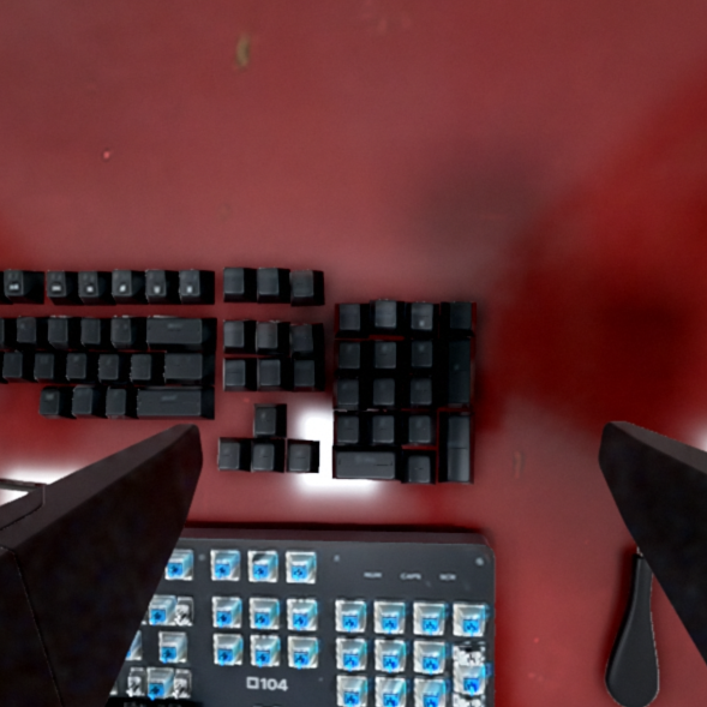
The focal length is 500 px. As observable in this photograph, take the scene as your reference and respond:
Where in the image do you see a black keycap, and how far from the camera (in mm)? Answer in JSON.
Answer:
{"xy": [343, 394], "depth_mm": 256}

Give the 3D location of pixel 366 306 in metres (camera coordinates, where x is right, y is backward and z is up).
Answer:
(0.007, -0.262, 0.024)

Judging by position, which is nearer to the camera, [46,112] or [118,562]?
[118,562]

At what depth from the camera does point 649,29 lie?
0.254 m

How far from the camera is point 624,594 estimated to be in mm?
253

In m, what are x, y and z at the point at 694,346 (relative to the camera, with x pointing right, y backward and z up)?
(0.170, -0.251, 0.003)

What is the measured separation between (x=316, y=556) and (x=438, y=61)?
0.259 metres

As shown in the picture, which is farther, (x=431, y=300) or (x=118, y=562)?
(x=431, y=300)

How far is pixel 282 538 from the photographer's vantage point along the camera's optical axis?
0.253m

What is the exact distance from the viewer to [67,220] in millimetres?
280

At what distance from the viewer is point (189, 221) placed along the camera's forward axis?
274mm

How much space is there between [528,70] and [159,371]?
24.8 cm

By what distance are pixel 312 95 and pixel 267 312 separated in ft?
0.386

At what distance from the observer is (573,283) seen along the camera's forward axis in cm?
25.6

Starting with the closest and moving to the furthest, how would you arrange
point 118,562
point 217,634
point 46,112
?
point 118,562 → point 217,634 → point 46,112

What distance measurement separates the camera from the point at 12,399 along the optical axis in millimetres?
282

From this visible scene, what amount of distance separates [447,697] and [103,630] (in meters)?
0.228

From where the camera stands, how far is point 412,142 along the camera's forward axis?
0.264m
